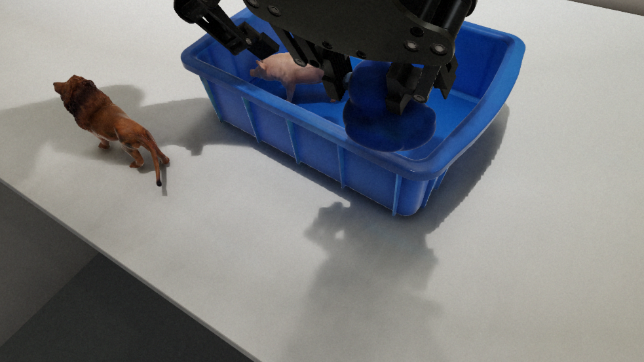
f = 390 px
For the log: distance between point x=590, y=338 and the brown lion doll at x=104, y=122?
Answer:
15.3 inches
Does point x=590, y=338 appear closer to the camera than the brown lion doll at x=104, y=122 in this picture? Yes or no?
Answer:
yes
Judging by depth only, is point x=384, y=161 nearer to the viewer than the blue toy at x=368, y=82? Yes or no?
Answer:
no
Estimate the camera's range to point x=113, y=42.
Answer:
19.1 inches
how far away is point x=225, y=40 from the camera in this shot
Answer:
11.4 inches
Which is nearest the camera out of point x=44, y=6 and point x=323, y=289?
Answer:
point x=323, y=289
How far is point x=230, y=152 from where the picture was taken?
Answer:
14.1 inches
